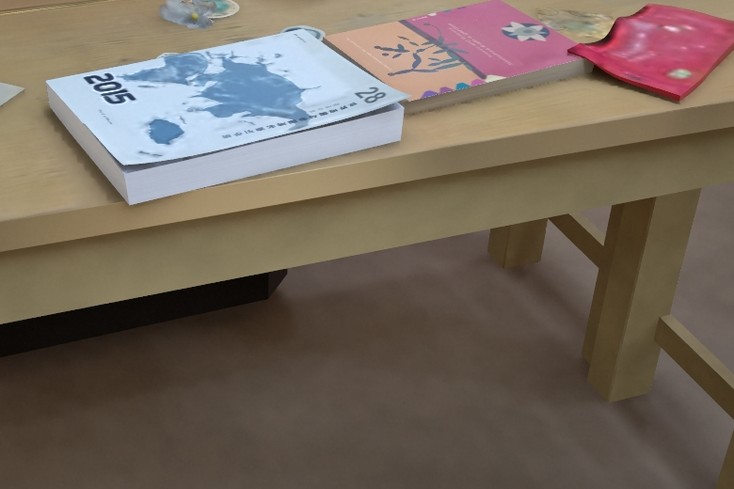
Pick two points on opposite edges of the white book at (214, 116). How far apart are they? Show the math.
Physical span ≈ 28.8 cm
Edge pixels: (79, 144), (383, 83)
Span in the image = √((383 − 79)² + (144 − 83)²) = 310 px
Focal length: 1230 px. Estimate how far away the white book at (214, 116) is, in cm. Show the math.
Distance from the camera = focal length × physical span ÷ span in the image = 1230 × 28.8 ÷ 310 = 114.3 cm
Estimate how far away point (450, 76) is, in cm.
121.6
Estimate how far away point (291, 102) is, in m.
1.129
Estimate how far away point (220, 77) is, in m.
1.172
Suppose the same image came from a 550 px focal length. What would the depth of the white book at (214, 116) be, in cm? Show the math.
Distance from the camera = focal length × physical span ÷ span in the image = 550 × 28.8 ÷ 310 = 51.1 cm
